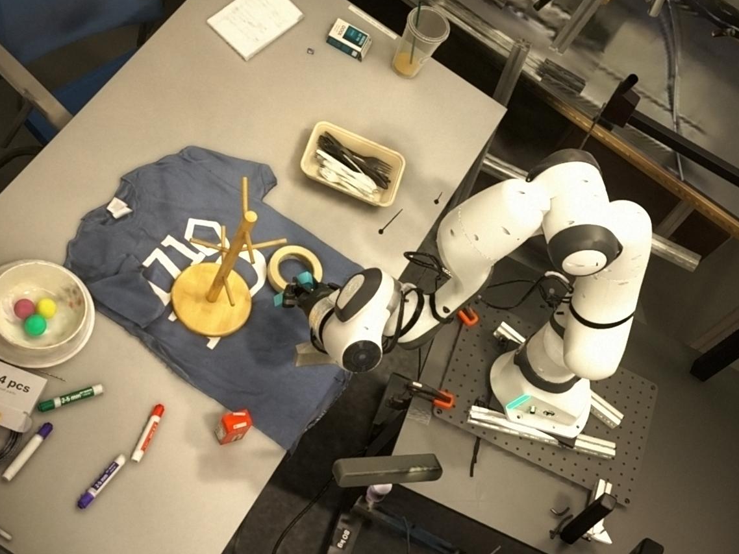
In camera coordinates, the small red carton at (234, 427) has a depth of 2.18 m.
The camera is separated from the plastic cup at (412, 61) by 2.76 m.
Straight-line distance, the small red carton at (234, 427) to the plastic cup at (412, 61): 1.04 m.
The scene depth at the white rectangular slab at (267, 12) is 2.77 m.
Measured from the camera, the wooden holder at (208, 310) is 2.35 m away.
The camera sees the spot at pixel (604, 255) at a depth of 1.81 m.
Of the spot at pixel (149, 218) and the spot at pixel (561, 251), the lower depth value goes to the spot at pixel (561, 251).
